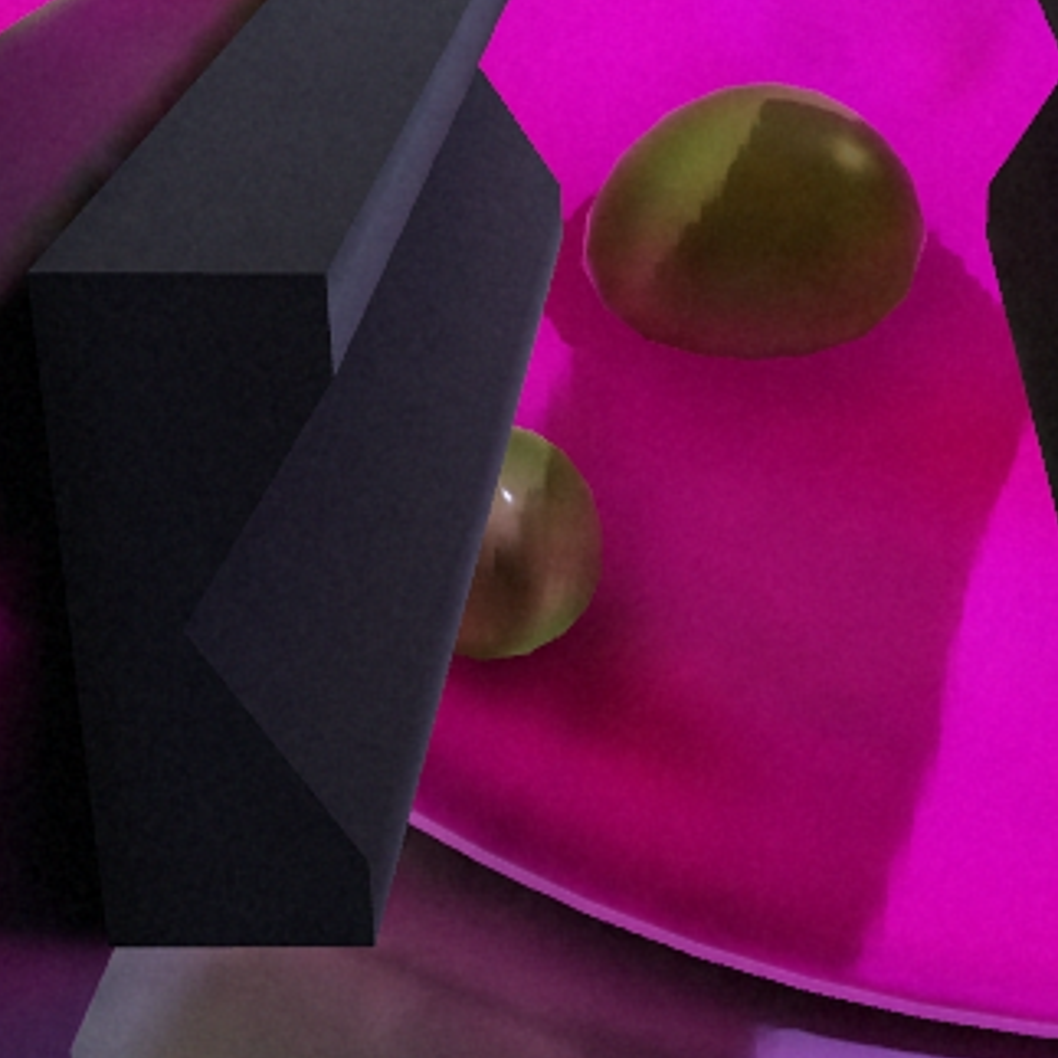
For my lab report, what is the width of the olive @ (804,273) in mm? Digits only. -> 19
